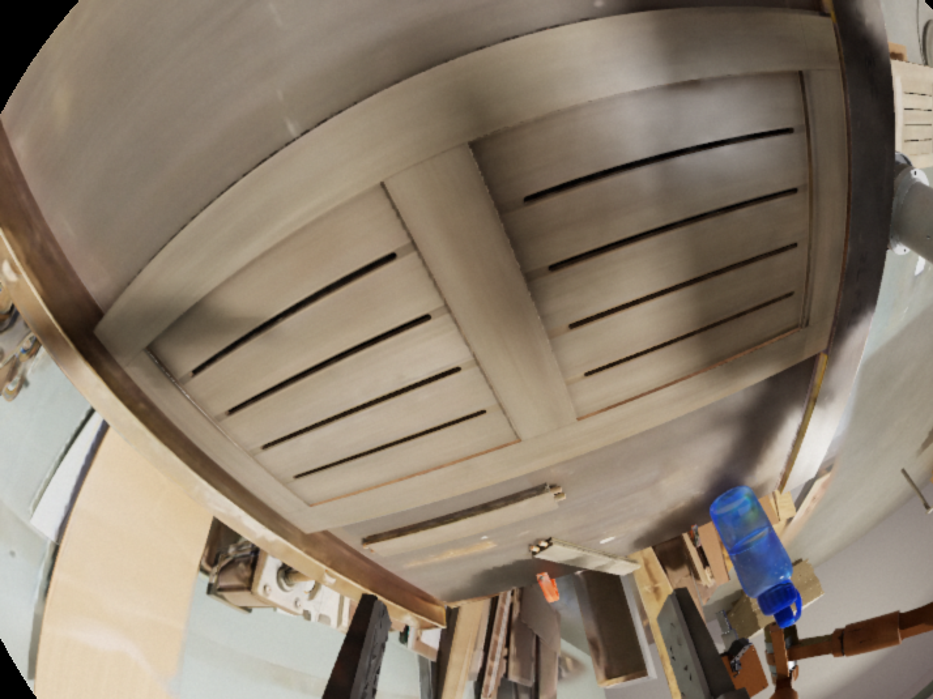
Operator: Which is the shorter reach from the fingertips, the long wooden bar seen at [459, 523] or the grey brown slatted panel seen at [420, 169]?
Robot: the grey brown slatted panel
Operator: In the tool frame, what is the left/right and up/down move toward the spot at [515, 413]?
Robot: right by 0.6 centimeters and down by 7.5 centimeters
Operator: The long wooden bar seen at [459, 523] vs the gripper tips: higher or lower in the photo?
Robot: higher
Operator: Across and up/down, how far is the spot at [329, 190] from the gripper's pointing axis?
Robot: left by 12.4 centimeters and up by 13.4 centimeters
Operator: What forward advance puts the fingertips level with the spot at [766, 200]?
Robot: 24.1 centimeters
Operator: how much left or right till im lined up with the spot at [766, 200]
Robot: right by 22.7 centimeters
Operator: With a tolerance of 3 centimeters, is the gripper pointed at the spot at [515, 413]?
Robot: no
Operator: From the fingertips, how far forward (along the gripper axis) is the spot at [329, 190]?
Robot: 19.3 centimeters
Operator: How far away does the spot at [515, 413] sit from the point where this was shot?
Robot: 37.8 centimeters
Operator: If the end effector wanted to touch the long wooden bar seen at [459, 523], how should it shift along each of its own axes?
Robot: left by 6.5 centimeters, down by 27.0 centimeters and forward by 31.5 centimeters
